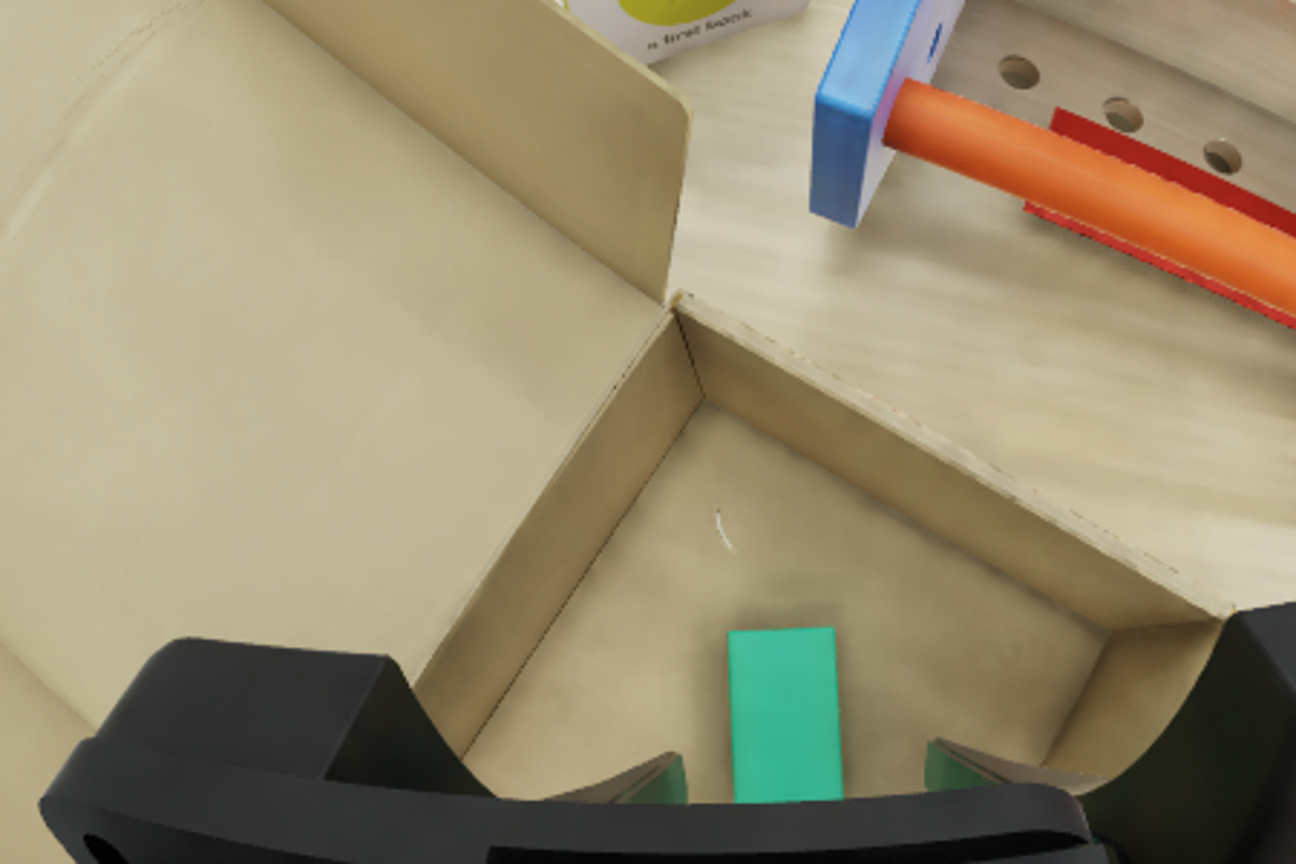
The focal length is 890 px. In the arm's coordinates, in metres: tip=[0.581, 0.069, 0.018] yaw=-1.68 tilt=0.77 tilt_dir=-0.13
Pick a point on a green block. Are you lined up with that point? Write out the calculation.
Green block: at (796, 698)
Spot straight below the gripper: (796, 734)
Offset right in the image ≈ 0.000 m
Offset up in the image ≈ 0.010 m
Image right, in the arm's axes = (cos(yaw), sin(yaw)) = (cos(-1.68), sin(-1.68)) = (-0.109, -0.994)
Image up, in the arm's axes = (-sin(yaw), cos(yaw)) = (0.994, -0.109)
Move = offset right × image right + offset up × image up = 0.000 × (-0.109, -0.994) + 0.010 × (0.994, -0.109) = (0.010, -0.001) m
New position = tip + move = (0.581, 0.069) + (0.010, -0.001) = (0.591, 0.068) m
Distance to move = √(0.010² + (-0.001)²) = 0.010 m
Lined up (within 0.02 m)? 0.010 < 0.02, so yes
